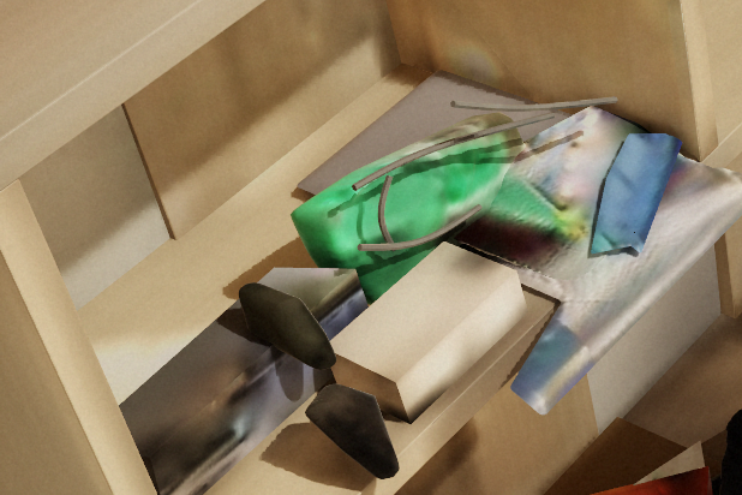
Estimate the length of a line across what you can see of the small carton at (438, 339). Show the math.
Real span ≈ 5.9 cm
Opposite edges: (389, 288), (467, 369)
Apparent span = sqrt((467 - 389)^2 + (369 - 288)^2) = 112 px
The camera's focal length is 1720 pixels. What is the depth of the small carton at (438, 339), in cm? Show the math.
Distance from the camera = focal length * real span / apparent span = 1720 * 5.9 / 112 = 90.6 cm
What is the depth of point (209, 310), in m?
0.948
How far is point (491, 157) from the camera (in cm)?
95.0
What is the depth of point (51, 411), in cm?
68.3
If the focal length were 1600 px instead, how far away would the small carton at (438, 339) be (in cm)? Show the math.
Distance from the camera = focal length * real span / apparent span = 1600 * 5.9 / 112 = 84.3 cm
